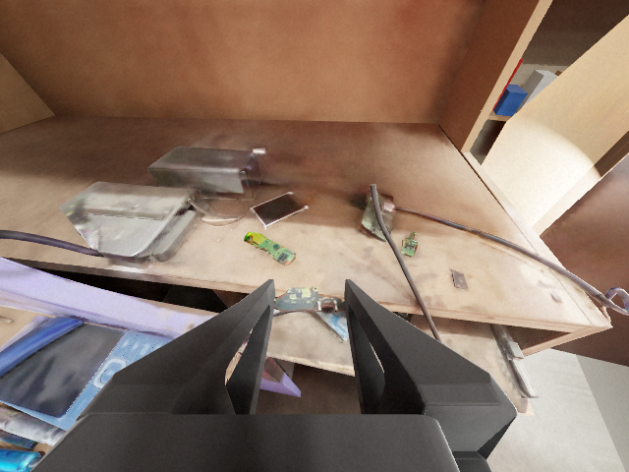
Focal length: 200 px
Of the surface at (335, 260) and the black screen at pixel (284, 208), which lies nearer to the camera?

surface at (335, 260)

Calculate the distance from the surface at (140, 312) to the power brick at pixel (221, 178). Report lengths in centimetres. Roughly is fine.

16

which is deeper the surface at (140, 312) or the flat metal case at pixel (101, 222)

flat metal case at pixel (101, 222)

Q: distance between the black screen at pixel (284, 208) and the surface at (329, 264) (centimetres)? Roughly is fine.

10

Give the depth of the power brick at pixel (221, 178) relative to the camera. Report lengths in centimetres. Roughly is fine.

24

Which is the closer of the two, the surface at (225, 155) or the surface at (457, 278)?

surface at (457, 278)

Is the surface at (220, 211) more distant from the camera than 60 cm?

No

